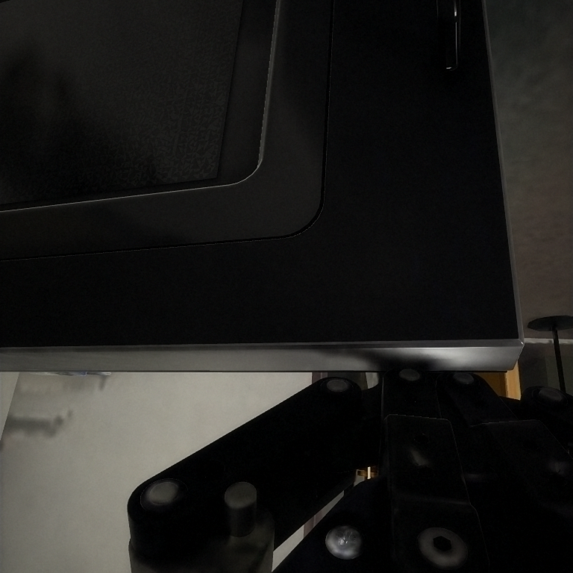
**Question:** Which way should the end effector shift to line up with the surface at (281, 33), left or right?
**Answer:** Going by the photo, left.

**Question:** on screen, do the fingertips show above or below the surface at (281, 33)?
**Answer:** The fingertips appear below the surface at (281, 33) in the frame.

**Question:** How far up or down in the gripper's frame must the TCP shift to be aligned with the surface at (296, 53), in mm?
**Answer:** Go 89 millimetres up.

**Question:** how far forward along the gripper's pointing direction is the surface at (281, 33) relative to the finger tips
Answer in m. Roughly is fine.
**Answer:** Approx. 0.02 metres.

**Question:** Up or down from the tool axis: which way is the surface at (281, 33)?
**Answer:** You'd move up.

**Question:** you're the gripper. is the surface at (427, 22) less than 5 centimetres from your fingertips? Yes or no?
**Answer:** No.

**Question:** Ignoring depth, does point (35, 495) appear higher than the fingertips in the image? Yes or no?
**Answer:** No.

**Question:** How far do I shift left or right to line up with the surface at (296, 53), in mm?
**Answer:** Best guess: 36 millimetres to the left.

